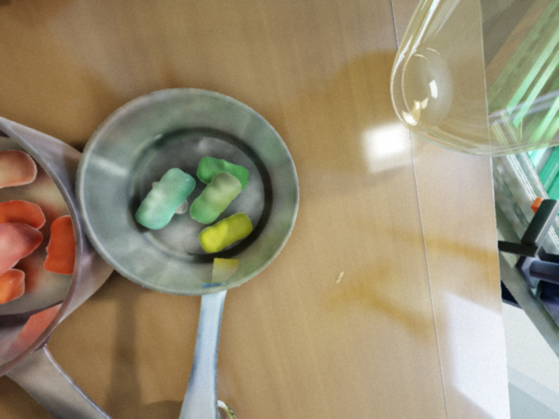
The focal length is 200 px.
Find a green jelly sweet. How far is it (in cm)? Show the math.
Position in the image: (171, 193)
Endpoints: (144, 226), (185, 173)
Apparent size = sqrt((185 - 144)^2 + (226 - 173)^2) = 67 px
True size: about 2.4 cm
Depth = focal length * true size / apparent size = 200 * 2.4 / 67 = 7.2 cm
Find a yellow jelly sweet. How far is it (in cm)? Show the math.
Position in the image: (216, 238)
Endpoints: (200, 245), (250, 221)
Apparent size = sqrt((250 - 200)^2 + (245 - 221)^2) = 55 px
True size: about 2.2 cm
Depth = focal length * true size / apparent size = 200 * 2.2 / 55 = 8.0 cm
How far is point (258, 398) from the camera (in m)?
0.102
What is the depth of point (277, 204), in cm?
8.6
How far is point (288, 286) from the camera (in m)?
0.103
